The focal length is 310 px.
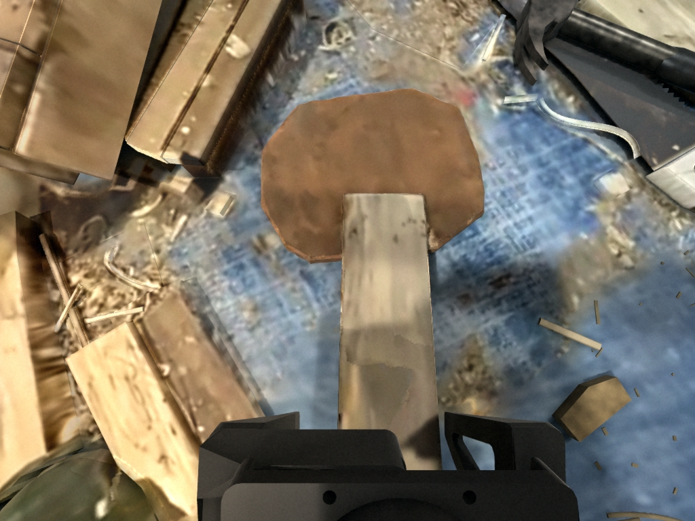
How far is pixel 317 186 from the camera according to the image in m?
0.27

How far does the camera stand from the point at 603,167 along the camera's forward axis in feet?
0.96

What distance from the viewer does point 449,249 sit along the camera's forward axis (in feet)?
0.91

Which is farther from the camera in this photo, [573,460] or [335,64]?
[335,64]

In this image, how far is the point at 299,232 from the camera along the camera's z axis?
0.826 ft

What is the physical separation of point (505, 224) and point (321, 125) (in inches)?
7.49

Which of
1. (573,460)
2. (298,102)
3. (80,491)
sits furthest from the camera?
(298,102)

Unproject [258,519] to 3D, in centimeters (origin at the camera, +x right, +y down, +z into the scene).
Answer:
(-2.5, 7.4, 8.9)

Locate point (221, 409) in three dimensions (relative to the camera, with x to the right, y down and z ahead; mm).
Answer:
(-96, 114, 239)

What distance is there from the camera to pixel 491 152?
0.30m

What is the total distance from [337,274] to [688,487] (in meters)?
0.32

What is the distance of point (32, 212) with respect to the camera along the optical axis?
287mm

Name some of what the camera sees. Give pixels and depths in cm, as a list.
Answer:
- black handled hammer (545, 16): 27.9 cm
- short plank (146, 409): 23.3 cm
- loose splint (587, 341): 25.8 cm
- brown plank (183, 334): 25.0 cm
- small wooden block (600, 397): 24.1 cm

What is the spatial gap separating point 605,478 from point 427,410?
16.9 centimetres

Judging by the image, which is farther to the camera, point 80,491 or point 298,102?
point 298,102

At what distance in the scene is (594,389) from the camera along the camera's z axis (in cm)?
24.3

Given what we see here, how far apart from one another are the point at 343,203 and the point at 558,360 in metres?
0.22

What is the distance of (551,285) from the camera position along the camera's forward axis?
0.889 feet
